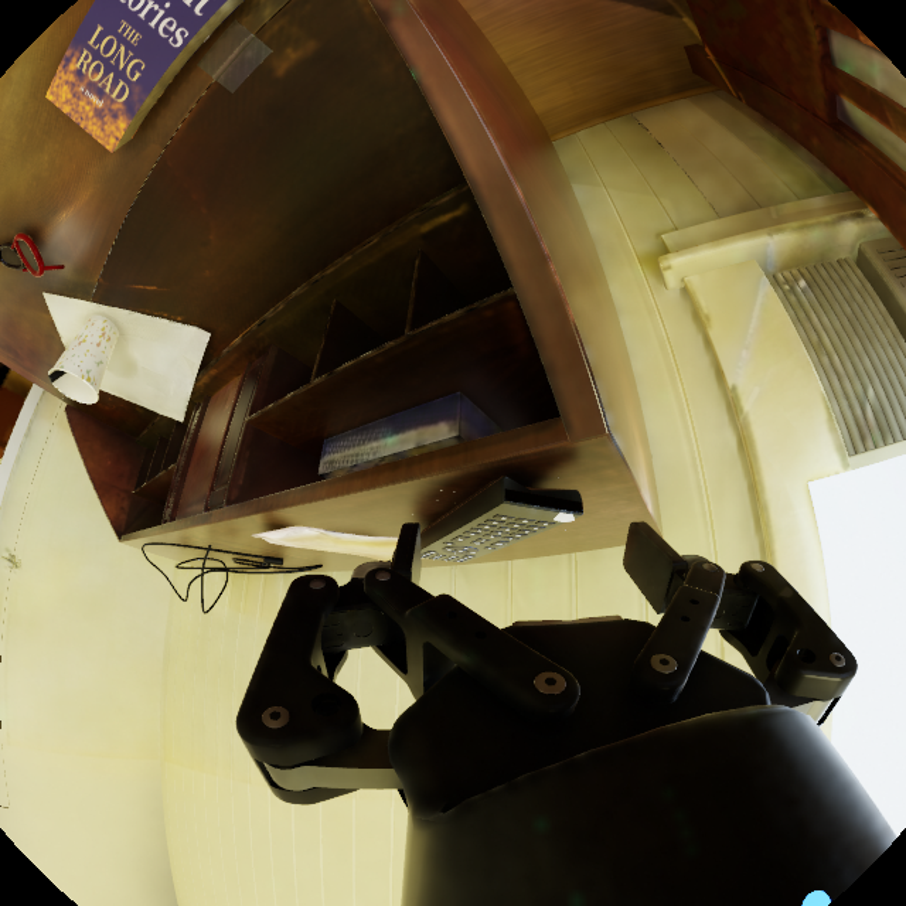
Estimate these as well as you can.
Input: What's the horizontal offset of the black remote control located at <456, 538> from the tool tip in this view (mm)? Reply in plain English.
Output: Measured sideways from the fingers, the position of the black remote control located at <456, 538> is 28 mm to the left.
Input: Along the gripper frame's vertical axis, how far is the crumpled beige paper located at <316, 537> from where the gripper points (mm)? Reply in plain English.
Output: The up/down offset of the crumpled beige paper located at <316, 537> from the tool axis, in gripper coordinates, is 101 mm down.
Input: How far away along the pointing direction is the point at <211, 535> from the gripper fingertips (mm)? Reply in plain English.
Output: Along the tool axis, the point at <211, 535> sits beyond the tool tip by 247 mm.
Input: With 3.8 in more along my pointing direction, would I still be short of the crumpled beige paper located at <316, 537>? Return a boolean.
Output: true
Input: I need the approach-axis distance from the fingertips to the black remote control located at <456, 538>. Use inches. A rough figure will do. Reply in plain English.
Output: In the pointing direction, the distance still to close between the jaws and the black remote control located at <456, 538> is 3 in.
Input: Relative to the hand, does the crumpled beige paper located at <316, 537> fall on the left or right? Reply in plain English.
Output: The side of the gripper that the crumpled beige paper located at <316, 537> is on is the left.
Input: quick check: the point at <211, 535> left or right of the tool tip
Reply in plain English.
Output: Compared with the jaws, the point at <211, 535> is off to the left.
